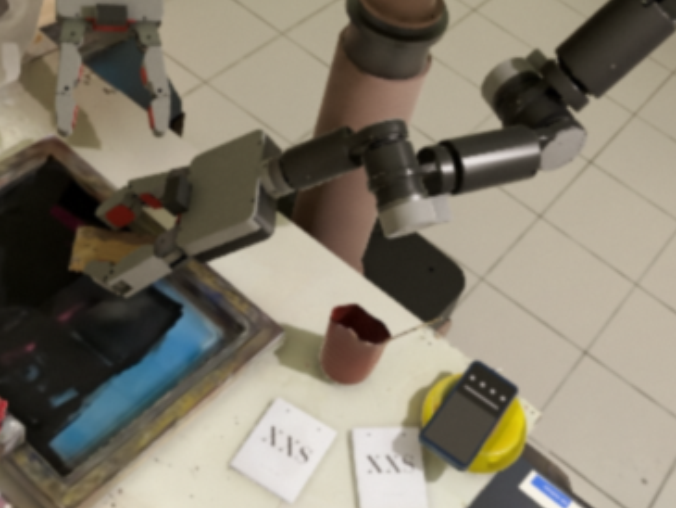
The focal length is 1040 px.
**I'm wondering whether the white printed card near column 289, row 462 is less wide than 0.2 feet.**
no

**Would the dark smartphone near column 484, row 405 make it through a 0.1 feet-wide passage?**
no

**the dark red cup near column 352, row 342 broader than 0.49 feet**
no

